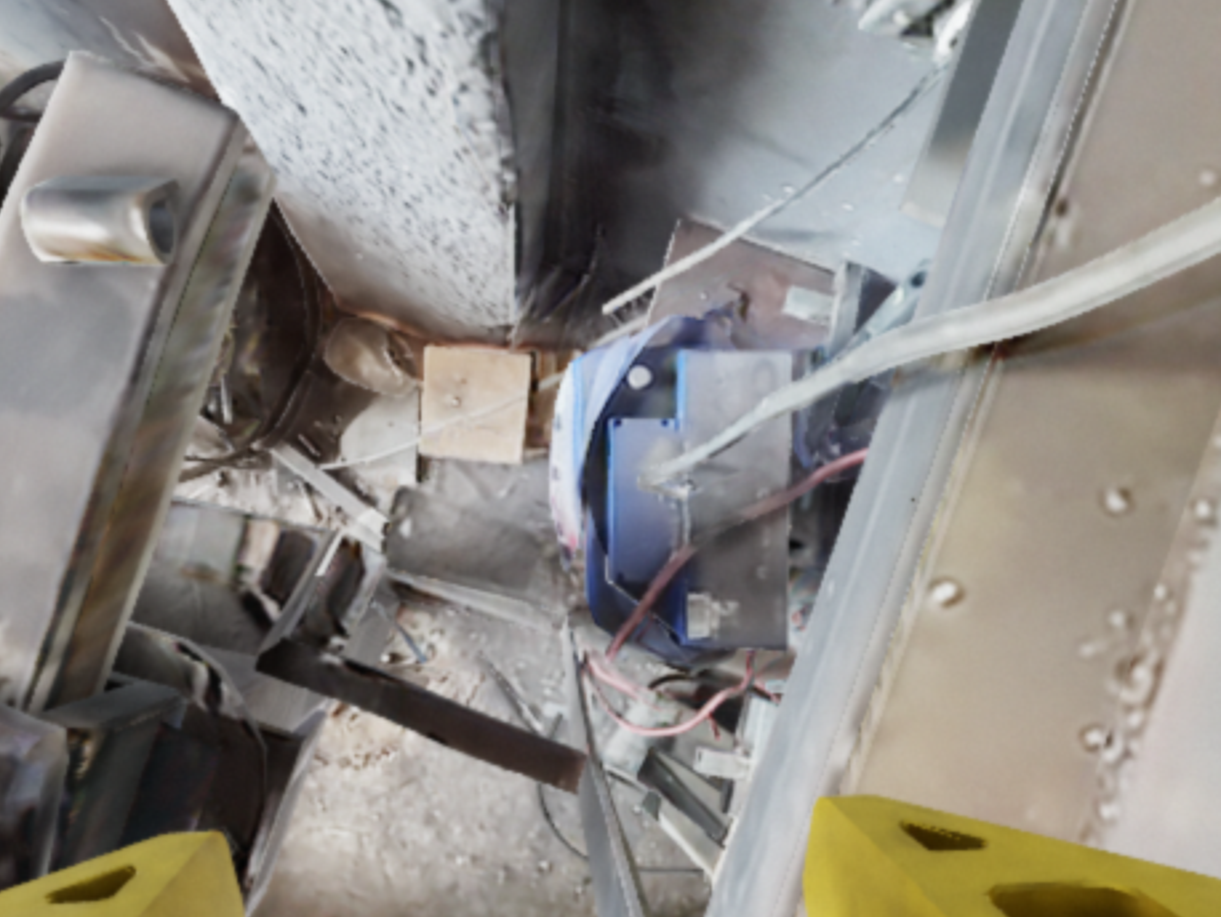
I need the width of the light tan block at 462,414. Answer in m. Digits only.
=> 0.113
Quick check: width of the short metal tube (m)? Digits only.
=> 0.025
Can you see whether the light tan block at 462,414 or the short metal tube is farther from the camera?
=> light tan block
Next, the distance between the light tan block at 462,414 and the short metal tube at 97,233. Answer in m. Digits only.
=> 0.802
